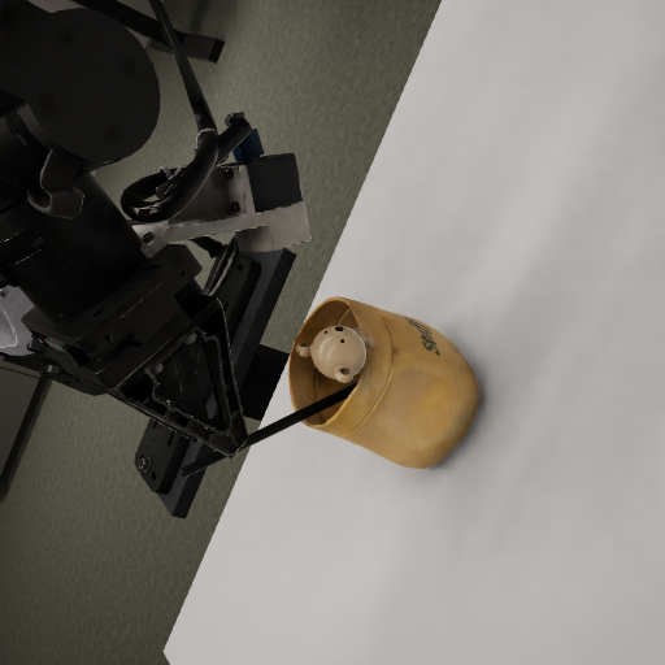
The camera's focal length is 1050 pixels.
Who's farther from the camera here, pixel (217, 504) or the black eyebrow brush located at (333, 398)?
pixel (217, 504)

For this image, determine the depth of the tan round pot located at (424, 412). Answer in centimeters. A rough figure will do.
55

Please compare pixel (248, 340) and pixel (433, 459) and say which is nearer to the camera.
pixel (433, 459)

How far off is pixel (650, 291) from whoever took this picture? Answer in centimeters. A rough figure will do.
49

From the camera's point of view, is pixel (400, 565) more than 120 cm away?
no

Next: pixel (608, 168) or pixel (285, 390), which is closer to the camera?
pixel (608, 168)

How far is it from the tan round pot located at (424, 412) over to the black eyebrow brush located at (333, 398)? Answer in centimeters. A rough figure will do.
5

